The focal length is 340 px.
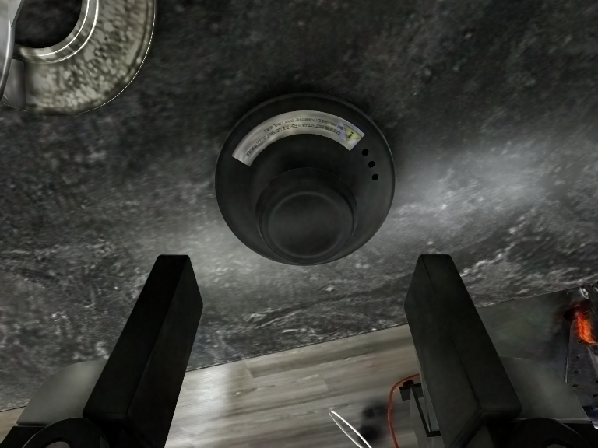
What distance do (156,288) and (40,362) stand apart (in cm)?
21.7

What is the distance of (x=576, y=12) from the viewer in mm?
132

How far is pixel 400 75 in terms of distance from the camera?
14.2 centimetres

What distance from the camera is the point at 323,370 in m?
1.48

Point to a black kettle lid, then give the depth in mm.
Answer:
[315,162], 139 mm

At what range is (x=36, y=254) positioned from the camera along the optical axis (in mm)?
183

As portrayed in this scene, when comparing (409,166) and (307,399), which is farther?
(307,399)

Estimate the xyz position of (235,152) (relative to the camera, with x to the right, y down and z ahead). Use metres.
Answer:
(-0.026, -0.029, 0.139)

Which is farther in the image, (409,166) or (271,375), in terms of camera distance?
(271,375)

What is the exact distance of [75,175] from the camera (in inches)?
6.38

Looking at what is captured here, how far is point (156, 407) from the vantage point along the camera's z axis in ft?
0.21

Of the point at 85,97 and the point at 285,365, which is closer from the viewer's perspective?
the point at 85,97

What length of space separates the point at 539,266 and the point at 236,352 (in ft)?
0.61

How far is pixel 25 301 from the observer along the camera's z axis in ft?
0.65

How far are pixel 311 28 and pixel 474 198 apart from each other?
0.361 feet

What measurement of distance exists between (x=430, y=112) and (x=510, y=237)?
0.08 metres

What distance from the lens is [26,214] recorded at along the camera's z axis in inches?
6.75

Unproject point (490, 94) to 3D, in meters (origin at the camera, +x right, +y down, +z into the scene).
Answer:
(0.083, -0.056, 0.146)
